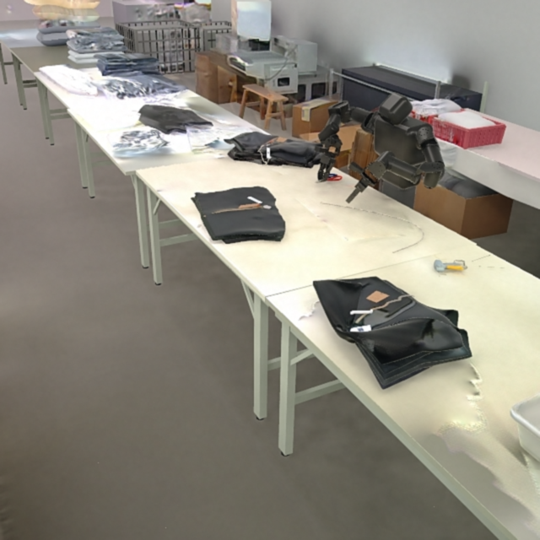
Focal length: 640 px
1. Is the folded black garment at (290, 150) farther from the camera than the folded dark garment at (225, 211), or is it the other way around?
The folded black garment.
2. Find the distance between the folded black garment at (290, 150) and the folded dark garment at (225, 211).
3.4 feet.
3. Can you tell how far pixel (195, 198) is from the camera?
11.9 feet.
4. What's the camera's distance to pixel (416, 243)?
10.4 feet.
5. please estimate depth for pixel (235, 231)
10.4 feet.
6. Pixel (333, 349) nearer to the lens than pixel (396, 104)?
Yes.
7. What's the depth of pixel (522, 348) in this frame?
7.8 feet.
